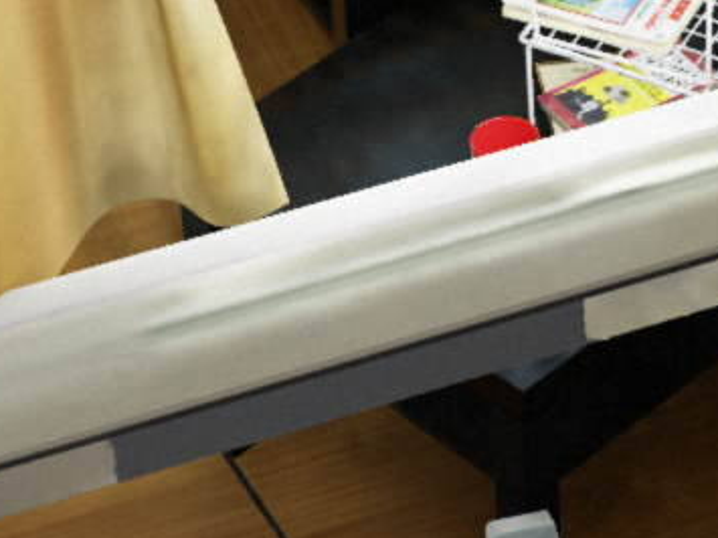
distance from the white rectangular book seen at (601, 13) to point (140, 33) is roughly 0.65 metres
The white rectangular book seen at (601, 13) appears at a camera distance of 4.27 metres.
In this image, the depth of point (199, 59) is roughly 3.74 metres.
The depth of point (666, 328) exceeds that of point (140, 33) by 0.71 metres.
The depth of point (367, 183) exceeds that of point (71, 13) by 0.62 metres.
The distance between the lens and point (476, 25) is 4.59 metres.
